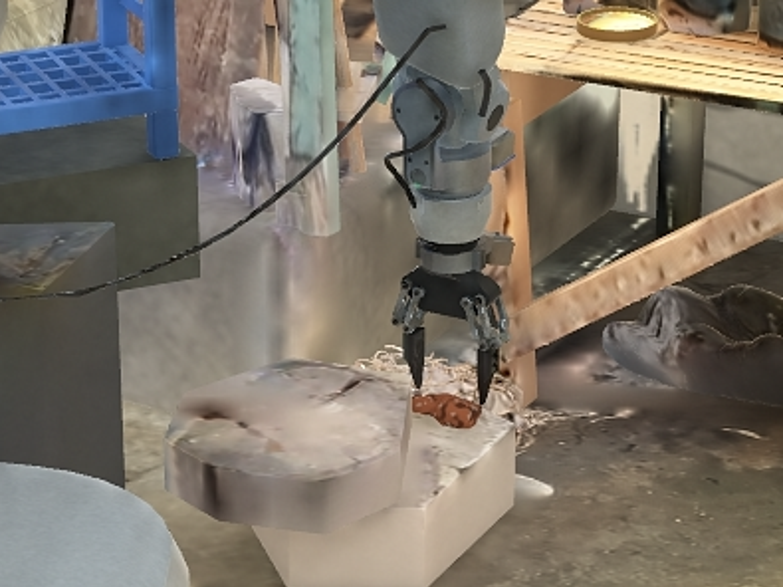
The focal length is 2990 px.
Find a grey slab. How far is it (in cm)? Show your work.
Position in the image: (256, 469)
Opposite edges: (168, 426), (406, 460)
Span in pixels = √((406 - 168)² + (460 - 426)²) = 240 px
True span ≈ 21.9 cm
Depth = focal length · true span / span in pixels = 2990 · 21.9 / 240 = 272.8 cm
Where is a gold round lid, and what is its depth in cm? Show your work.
Position in the image: (615, 22)
Opposite edges: (576, 25), (658, 25)
Span in pixels = 658 - 576 = 82 px
True span ≈ 8.0 cm
Depth = focal length · true span / span in pixels = 2990 · 8.0 / 82 = 291.7 cm
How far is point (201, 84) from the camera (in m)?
3.06
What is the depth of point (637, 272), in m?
2.90
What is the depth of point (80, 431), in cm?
255.5
